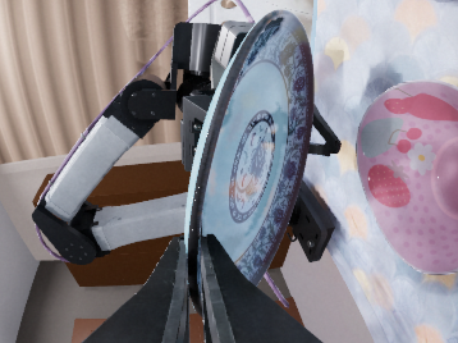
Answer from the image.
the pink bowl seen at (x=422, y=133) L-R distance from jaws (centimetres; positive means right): 19.8
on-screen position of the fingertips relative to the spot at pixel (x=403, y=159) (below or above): below
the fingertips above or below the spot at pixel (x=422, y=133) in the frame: below
